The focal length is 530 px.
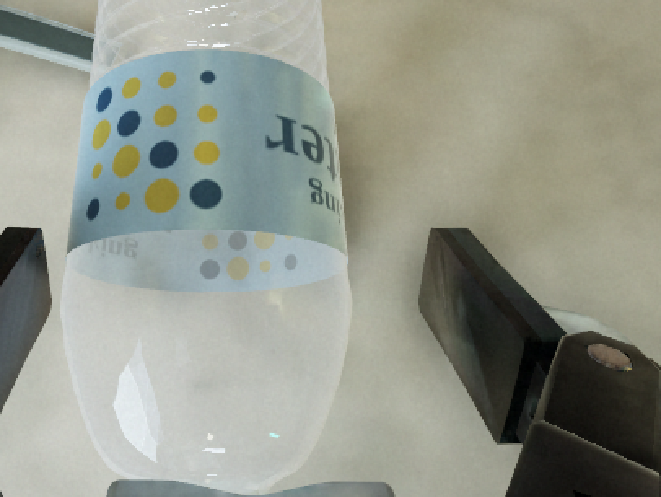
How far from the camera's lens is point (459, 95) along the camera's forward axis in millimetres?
154

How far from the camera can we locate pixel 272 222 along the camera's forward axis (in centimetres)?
9.5

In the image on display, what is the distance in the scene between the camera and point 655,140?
0.145 m

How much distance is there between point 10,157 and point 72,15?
2.39 inches

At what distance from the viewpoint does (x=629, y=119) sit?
147 mm

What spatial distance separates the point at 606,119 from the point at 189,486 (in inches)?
5.31

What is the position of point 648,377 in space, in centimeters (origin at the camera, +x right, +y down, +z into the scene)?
(3.8, 1.5, 8.0)

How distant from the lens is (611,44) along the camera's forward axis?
15.2cm

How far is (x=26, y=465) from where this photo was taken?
0.146 m

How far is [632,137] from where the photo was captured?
0.479 ft

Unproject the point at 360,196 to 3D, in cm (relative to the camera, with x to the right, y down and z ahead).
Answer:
(0.7, -1.5, 15.1)

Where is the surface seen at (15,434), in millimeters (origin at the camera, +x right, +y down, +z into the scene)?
(-92, 53, 148)

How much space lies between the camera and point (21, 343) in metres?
0.096

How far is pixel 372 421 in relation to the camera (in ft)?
0.455
